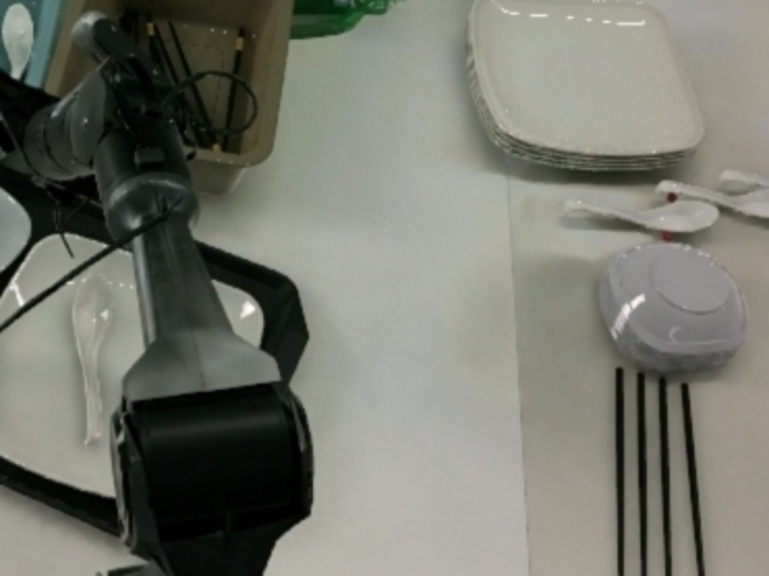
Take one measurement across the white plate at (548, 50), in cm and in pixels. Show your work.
Real size ≈ 24.0 cm
Edge pixels: (474, 69), (690, 82)
Size in the image = √((690 - 474)² + (82 - 69)²) = 216 px
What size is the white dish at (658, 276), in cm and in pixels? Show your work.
Real size ≈ 12.0 cm
Edge pixels: (620, 309), (739, 286)
Size in the image = √((739 - 620)² + (309 - 286)²) = 121 px
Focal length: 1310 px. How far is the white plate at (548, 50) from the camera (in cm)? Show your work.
Distance from the camera = focal length · real size / size in the image = 1310 · 24.0 / 216 = 145.6 cm
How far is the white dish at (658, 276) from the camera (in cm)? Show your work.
Distance from the camera = focal length · real size / size in the image = 1310 · 12.0 / 121 = 129.9 cm
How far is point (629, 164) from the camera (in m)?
1.366
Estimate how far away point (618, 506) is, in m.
1.125
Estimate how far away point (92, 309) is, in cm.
119.6
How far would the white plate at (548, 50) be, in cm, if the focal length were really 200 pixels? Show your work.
Distance from the camera = focal length · real size / size in the image = 200 · 24.0 / 216 = 22.2 cm
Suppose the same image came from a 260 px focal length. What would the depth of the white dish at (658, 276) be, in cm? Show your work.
Distance from the camera = focal length · real size / size in the image = 260 · 12.0 / 121 = 25.8 cm
